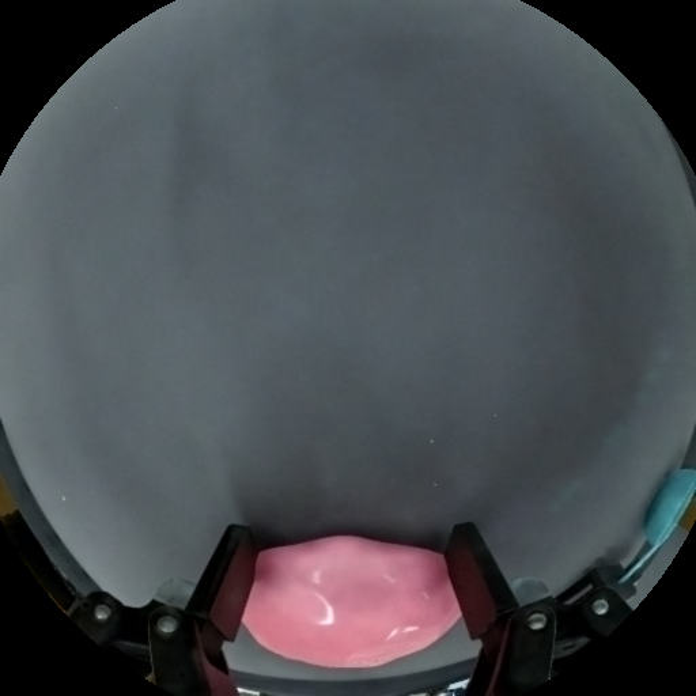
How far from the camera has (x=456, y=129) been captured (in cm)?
5.7

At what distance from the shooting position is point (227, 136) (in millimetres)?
57

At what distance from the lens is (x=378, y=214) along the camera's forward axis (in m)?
0.062

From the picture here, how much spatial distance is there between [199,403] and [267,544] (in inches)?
2.31

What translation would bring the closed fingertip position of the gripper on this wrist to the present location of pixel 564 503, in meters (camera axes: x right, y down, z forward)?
(0.097, 0.005, 0.000)

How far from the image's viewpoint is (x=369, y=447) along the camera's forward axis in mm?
71

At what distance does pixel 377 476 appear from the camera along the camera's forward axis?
7.2 cm

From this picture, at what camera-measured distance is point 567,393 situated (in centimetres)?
7.0

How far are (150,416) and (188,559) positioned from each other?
76 mm

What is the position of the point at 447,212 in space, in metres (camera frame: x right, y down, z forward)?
(0.027, -0.036, 0.062)

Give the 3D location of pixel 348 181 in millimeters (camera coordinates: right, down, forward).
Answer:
(0, -43, 60)

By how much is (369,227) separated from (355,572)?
9.8 cm

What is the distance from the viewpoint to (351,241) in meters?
0.063

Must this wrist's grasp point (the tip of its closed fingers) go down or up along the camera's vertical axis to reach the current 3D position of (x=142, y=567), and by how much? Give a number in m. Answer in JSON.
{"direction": "down", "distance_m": 0.063}

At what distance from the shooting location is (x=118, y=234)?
0.060 m

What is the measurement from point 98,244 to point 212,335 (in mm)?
62

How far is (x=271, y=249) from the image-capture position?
6.3 centimetres

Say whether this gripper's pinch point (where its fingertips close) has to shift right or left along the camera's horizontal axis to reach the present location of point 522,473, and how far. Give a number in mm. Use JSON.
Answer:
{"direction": "right", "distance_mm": 61}

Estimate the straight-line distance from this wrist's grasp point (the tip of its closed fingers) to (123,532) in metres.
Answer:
0.122

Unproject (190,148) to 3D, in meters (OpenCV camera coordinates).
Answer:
(-0.049, -0.062, 0.057)

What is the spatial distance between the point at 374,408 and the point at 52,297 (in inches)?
5.46

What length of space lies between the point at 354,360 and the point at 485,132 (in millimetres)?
83
